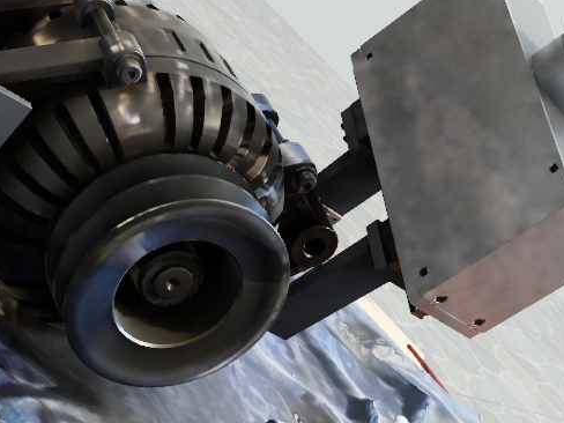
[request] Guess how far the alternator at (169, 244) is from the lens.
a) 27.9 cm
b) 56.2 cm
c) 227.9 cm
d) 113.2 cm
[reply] b
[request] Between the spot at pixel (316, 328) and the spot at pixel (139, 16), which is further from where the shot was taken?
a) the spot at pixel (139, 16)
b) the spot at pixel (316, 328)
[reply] b
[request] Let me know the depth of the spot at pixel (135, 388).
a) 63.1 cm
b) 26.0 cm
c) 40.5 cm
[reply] a
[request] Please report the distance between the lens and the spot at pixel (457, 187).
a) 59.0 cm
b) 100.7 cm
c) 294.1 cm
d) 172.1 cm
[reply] a
